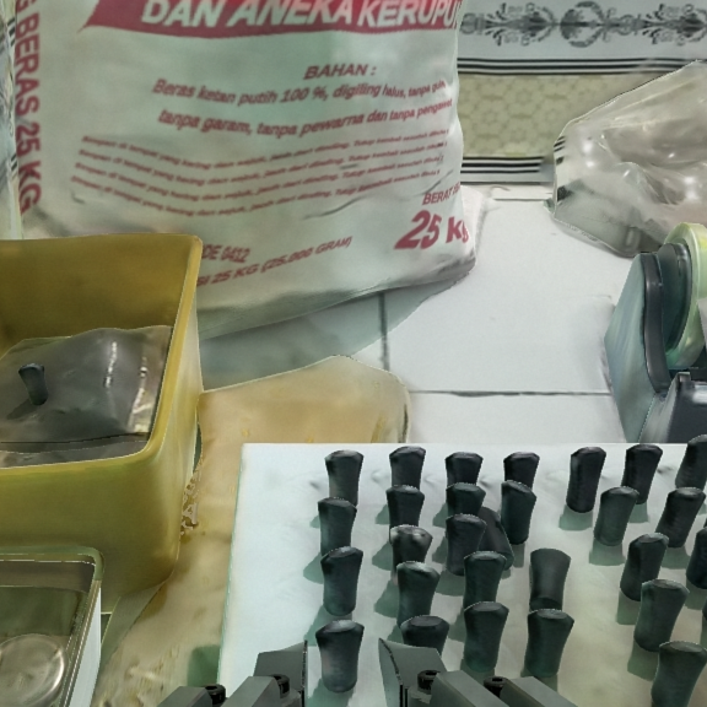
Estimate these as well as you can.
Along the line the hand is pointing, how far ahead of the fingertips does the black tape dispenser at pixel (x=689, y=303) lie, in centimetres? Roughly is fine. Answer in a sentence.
Moving straight along its axis, the tool tip reaches the level of the black tape dispenser at pixel (x=689, y=303) after 24 centimetres.
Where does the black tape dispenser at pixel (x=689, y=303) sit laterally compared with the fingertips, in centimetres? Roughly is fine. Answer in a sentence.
The side offset from the fingertips to the black tape dispenser at pixel (x=689, y=303) works out to 23 centimetres right.
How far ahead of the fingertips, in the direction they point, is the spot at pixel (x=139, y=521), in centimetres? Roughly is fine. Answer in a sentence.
The fingertips would come level with the spot at pixel (x=139, y=521) after a forward move of 13 centimetres.
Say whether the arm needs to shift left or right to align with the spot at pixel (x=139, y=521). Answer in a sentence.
Measured against the claw, the spot at pixel (x=139, y=521) lies left.
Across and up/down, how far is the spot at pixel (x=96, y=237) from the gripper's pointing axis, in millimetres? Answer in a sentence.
It's 147 millimetres left and 177 millimetres up in the gripper's frame.
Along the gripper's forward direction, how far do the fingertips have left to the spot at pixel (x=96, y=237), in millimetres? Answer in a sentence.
The along-axis distance from the fingertips to the spot at pixel (x=96, y=237) works out to 257 millimetres.
